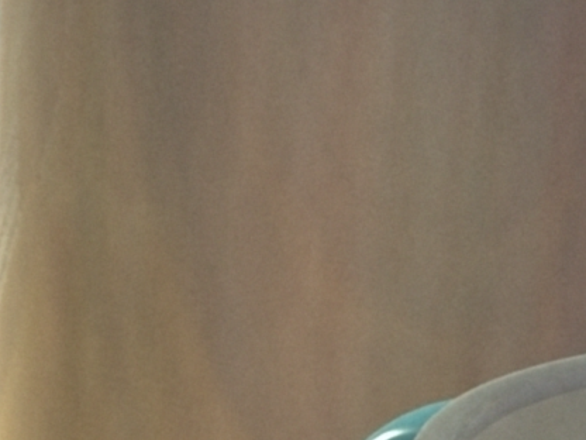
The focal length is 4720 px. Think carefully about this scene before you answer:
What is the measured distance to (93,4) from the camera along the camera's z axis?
0.456 m

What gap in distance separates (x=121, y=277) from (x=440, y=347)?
0.032 metres

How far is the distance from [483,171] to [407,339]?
0.018 m

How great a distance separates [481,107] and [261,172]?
0.022m

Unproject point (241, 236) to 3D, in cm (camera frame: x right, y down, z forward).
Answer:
(-0.5, 0.2, 45.1)

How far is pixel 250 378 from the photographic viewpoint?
454 millimetres

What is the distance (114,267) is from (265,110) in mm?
24

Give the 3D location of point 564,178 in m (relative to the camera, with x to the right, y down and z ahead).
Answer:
(0.026, -0.004, 0.450)

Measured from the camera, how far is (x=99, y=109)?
457 millimetres

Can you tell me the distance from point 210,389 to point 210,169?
0.022 meters

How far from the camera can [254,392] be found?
454 millimetres

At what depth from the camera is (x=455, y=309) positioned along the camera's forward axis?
1.478 ft

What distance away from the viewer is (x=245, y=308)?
1.483 feet

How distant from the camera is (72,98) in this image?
46.0 cm

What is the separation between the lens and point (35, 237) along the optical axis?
18.42 inches

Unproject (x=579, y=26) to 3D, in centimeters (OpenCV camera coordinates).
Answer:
(2.7, -1.8, 44.7)

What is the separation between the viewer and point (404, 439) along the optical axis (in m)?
0.317
